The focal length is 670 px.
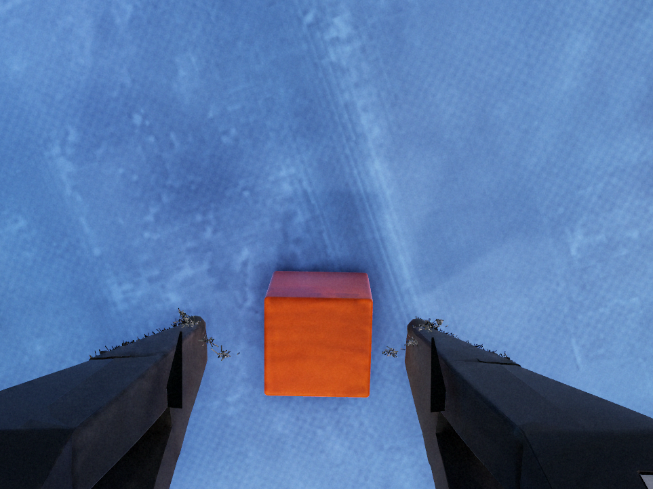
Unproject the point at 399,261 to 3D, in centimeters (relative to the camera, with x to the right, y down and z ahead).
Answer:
(2.0, 0.5, 18.0)

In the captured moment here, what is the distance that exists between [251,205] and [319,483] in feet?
0.271

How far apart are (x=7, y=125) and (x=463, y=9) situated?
119 mm

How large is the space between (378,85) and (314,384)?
0.248 ft

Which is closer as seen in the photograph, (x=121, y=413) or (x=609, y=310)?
(x=121, y=413)

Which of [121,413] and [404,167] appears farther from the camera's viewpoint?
[404,167]

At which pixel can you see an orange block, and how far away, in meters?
(310, 311), 0.156 meters

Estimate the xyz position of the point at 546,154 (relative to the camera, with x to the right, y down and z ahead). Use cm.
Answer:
(5.7, -2.3, 17.3)

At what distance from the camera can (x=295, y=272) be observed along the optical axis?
0.178 metres

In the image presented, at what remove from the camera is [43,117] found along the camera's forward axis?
6.79 inches

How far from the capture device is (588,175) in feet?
0.571

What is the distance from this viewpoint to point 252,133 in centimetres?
17.3

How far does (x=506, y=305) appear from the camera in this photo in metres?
0.182

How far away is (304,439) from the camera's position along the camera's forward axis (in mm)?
191

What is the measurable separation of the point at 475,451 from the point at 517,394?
12 mm

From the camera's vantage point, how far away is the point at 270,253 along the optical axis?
0.179 meters

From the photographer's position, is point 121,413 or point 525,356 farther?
point 525,356

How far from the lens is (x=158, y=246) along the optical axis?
0.589ft
